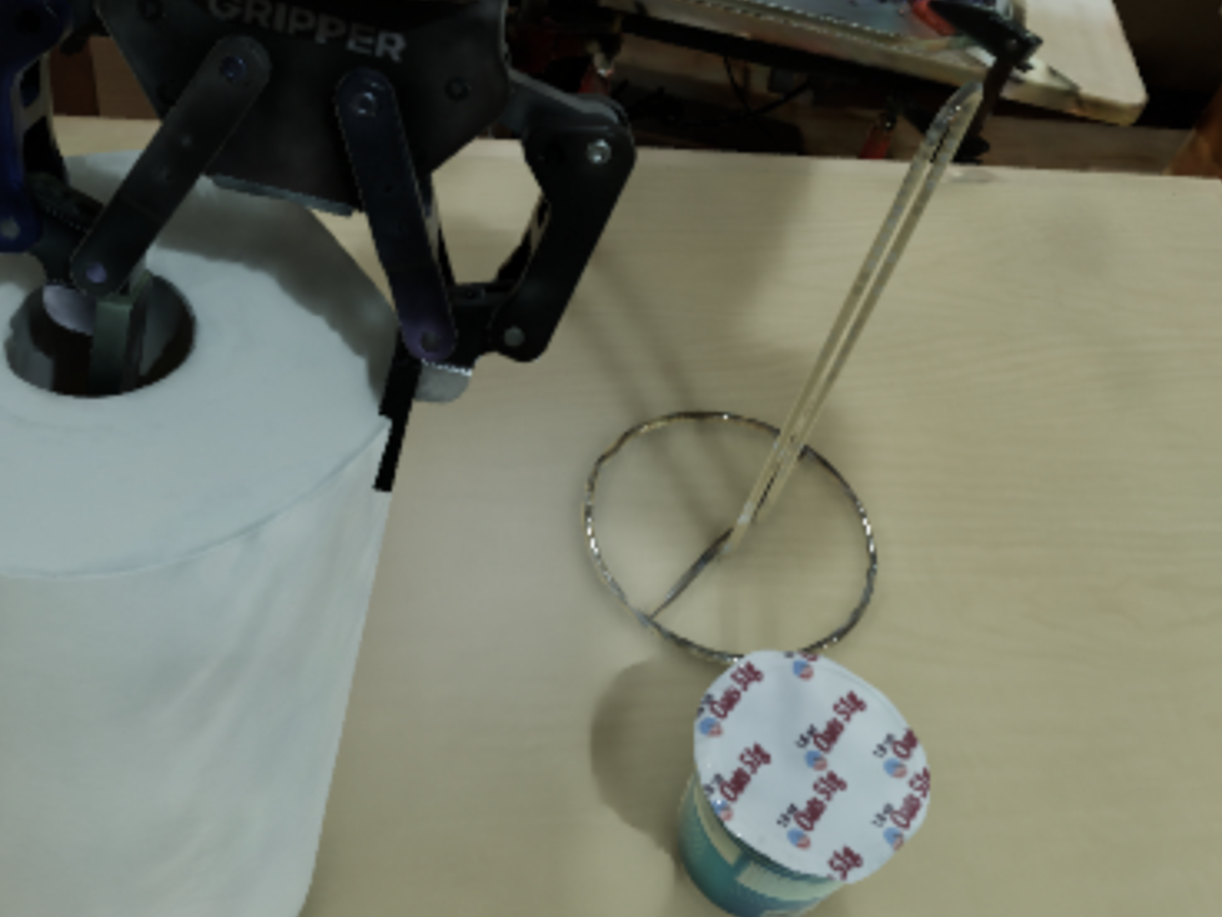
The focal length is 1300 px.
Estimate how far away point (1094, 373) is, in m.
0.82
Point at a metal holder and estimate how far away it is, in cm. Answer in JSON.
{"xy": [967, 91], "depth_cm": 45.8}
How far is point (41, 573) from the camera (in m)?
0.26
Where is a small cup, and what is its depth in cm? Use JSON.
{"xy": [791, 792], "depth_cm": 49.8}
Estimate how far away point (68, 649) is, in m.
0.28
